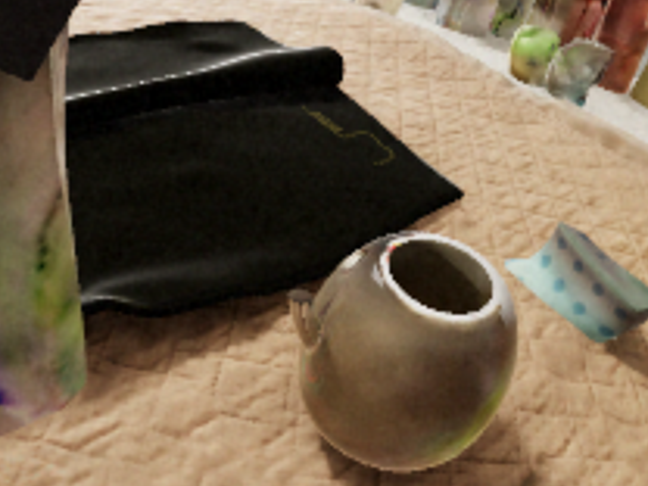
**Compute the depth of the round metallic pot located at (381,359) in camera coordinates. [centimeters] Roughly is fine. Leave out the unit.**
18

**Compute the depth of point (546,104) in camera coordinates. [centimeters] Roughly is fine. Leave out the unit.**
52

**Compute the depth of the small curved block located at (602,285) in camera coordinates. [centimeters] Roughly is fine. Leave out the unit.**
30

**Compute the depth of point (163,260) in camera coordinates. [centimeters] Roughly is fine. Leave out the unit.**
29

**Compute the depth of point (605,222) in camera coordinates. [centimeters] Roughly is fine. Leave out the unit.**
41

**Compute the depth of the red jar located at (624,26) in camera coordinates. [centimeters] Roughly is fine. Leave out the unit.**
68

